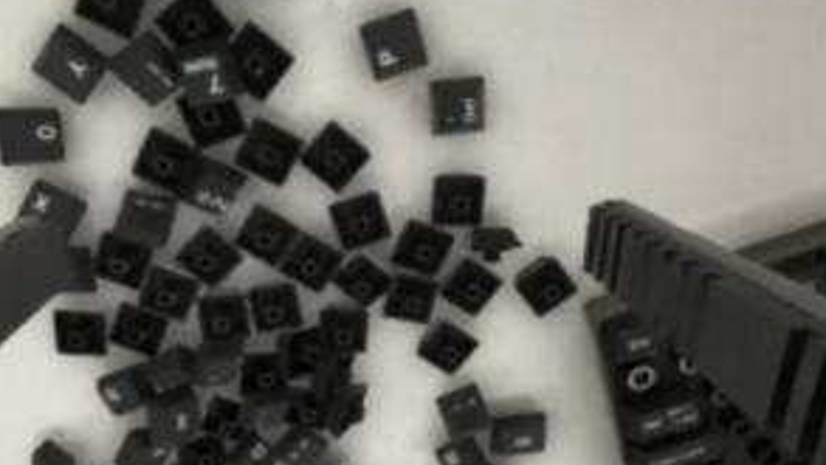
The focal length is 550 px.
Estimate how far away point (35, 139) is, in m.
0.173
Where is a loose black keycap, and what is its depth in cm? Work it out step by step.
Pixel: (396, 57)
Endpoints: (385, 17), (404, 73)
Apparent size = sqrt((404 - 385)^2 + (73 - 17)^2) = 59 px
Physical size: about 1.8 cm
Distance = focal length * physical size / apparent size = 550 * 1.8 / 59 = 16.8 cm
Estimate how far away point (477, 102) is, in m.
0.176
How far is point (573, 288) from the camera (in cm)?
20.5
